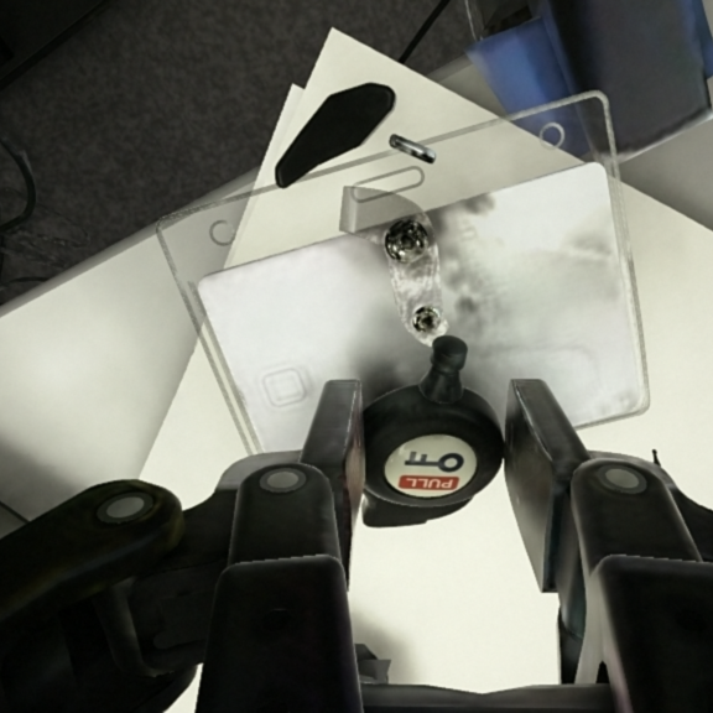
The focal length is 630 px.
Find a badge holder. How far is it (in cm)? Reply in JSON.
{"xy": [550, 289], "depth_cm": 13.1}
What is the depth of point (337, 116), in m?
0.113
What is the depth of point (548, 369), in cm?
13.7
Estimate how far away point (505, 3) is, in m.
0.184
